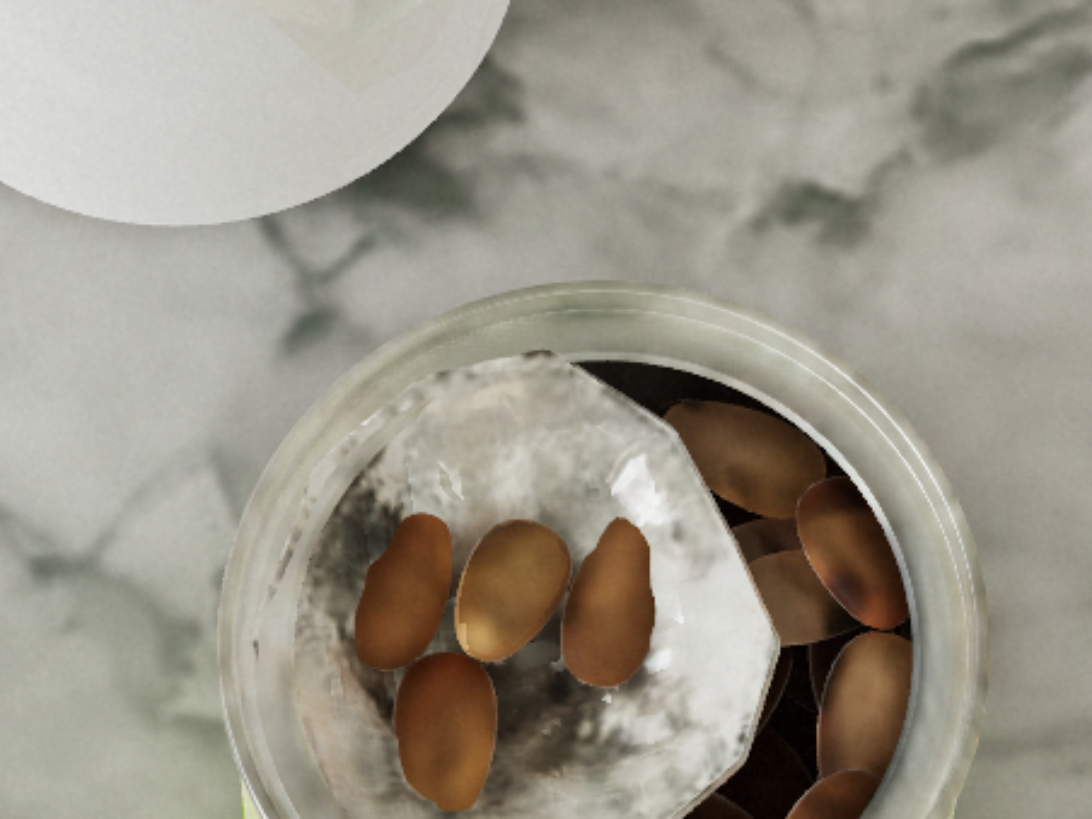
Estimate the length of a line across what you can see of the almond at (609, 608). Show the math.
Real size ≈ 2.0 cm
Edges: (596, 685), (626, 519)
Size in pixels = √((626 − 596)² + (685 − 519)²) = 169 px
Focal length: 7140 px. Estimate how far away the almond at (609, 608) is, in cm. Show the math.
Distance from the camera = focal length × real size / size in pixels = 7140 × 2.0 / 169 = 84.5 cm
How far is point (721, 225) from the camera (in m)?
0.880
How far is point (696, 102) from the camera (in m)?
0.887
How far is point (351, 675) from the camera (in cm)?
80.5
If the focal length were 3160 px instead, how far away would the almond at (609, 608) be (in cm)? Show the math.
Distance from the camera = focal length × real size / size in pixels = 3160 × 2.0 / 169 = 37.4 cm
